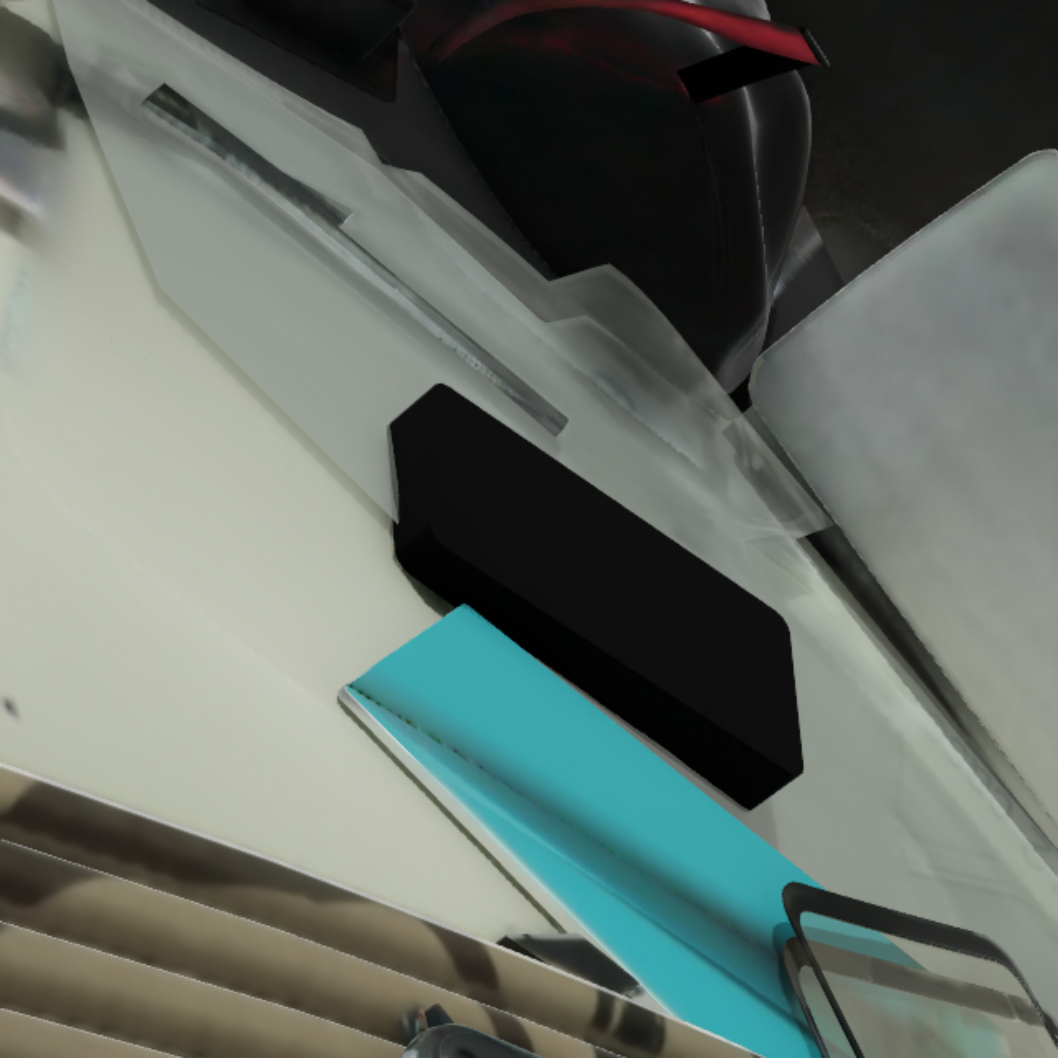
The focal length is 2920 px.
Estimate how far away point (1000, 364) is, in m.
0.506
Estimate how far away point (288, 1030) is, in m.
0.303
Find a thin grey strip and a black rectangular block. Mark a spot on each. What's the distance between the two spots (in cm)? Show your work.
Thin grey strip: at (212, 138), depth ≈ 43.6 cm
Black rectangular block: at (658, 665), depth ≈ 41.8 cm
Difference in the image plane ≈ 10.2 cm
Depth difference = 43.6 − 41.8 = 1.8 cm
Total distance = √(difference in the image plane² + depth difference²) = √(10.2² + 1.8²) = 10.4 cm
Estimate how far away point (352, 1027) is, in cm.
31.7
